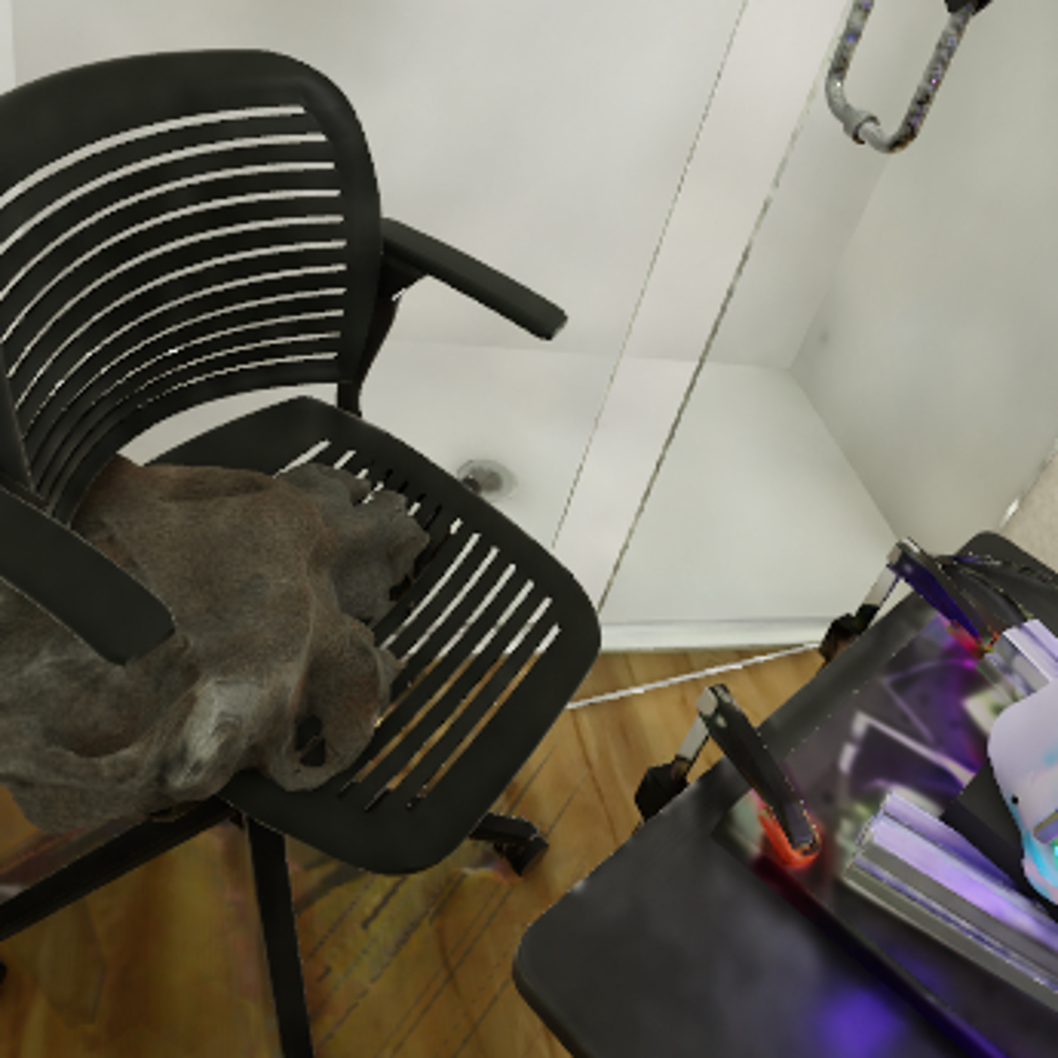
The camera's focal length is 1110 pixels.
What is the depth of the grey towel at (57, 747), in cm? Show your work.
Real span ~ 11.8 cm
Opposite edges: (43, 675), (73, 830)
Apparent span = sqrt((73 - 43)**2 + (830 - 675)**2) = 158 px
Distance = focal length * real span / apparent span = 1110 * 11.8 / 158 = 82.9 cm
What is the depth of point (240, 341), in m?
1.072
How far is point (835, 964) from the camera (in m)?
0.613
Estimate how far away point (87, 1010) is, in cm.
115.6
